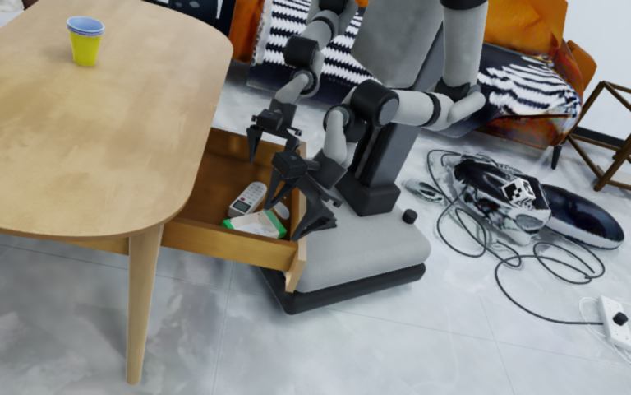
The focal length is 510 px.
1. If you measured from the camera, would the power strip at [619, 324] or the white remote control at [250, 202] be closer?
white remote control
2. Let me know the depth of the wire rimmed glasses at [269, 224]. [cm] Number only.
102.6
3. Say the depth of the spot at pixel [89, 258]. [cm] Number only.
128.7
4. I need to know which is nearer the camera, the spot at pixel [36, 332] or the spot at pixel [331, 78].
spot at pixel [36, 332]
